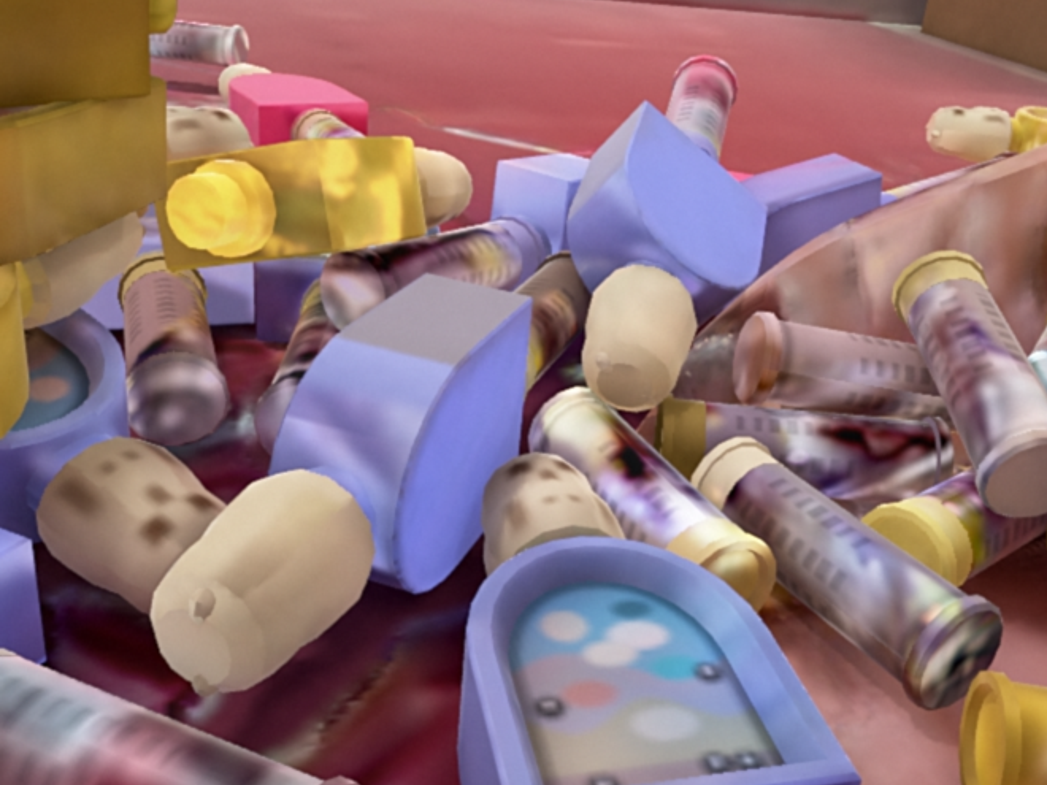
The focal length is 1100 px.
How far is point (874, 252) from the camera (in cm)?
28.7
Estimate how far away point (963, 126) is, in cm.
51.0
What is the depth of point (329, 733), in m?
0.18
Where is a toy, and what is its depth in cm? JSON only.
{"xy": [662, 233], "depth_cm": 27.9}
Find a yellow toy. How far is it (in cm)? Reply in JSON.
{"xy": [400, 186], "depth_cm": 28.0}
